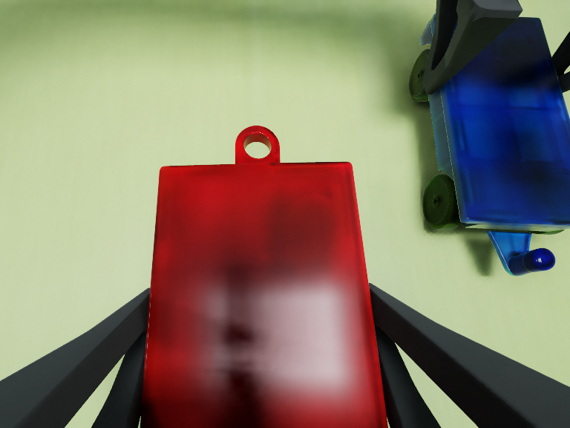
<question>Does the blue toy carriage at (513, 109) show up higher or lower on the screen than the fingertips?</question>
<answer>higher</answer>
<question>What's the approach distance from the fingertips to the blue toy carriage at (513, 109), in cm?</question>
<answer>11</answer>
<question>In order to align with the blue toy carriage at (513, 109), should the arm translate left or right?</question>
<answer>right</answer>
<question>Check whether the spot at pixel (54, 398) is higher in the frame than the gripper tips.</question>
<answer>no</answer>
